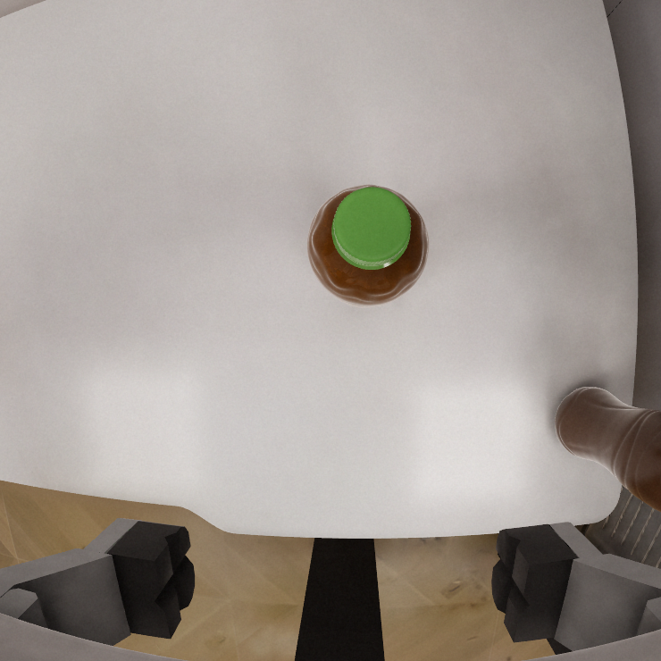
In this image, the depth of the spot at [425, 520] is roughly 40 cm.
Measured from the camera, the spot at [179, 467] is 40 cm away.
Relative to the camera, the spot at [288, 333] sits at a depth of 39 cm.
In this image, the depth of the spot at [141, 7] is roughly 39 cm.
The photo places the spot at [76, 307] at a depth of 40 cm.
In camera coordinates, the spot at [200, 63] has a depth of 39 cm.
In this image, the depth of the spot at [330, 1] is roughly 38 cm.
